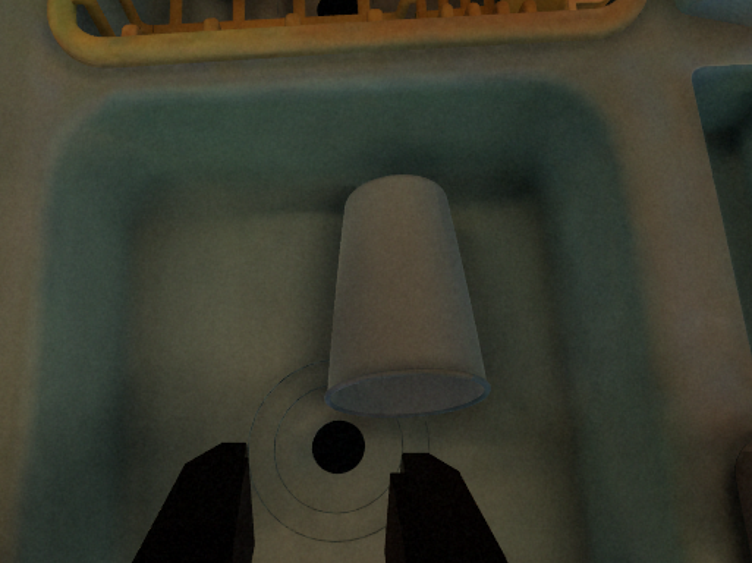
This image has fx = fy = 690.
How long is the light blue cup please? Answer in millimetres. 80 mm
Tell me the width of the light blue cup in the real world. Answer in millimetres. 42 mm
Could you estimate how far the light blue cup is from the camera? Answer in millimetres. 193 mm
